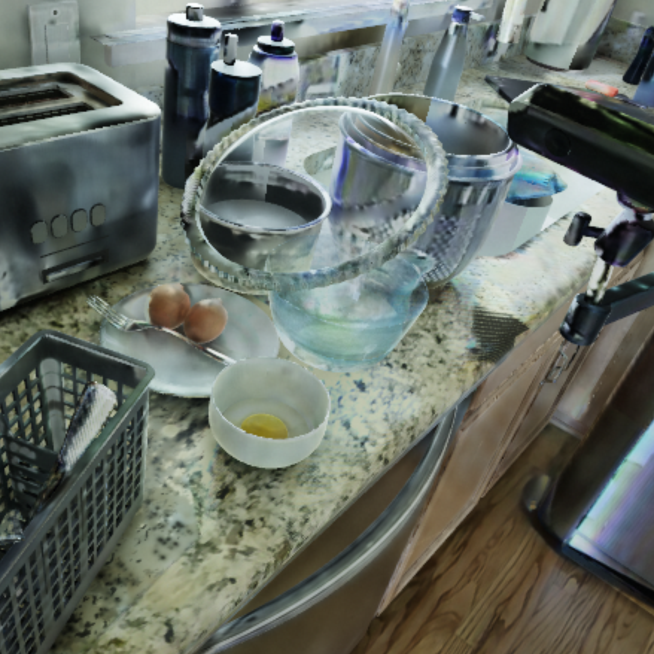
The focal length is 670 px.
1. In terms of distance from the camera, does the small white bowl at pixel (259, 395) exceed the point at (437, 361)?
no
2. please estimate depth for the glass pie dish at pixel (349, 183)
roughly 686 mm
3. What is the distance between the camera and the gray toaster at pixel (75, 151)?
roughly 648 mm
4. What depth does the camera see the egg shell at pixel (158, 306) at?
roughly 685 mm
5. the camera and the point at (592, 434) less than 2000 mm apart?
yes
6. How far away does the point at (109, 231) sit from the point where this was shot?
roughly 734 mm
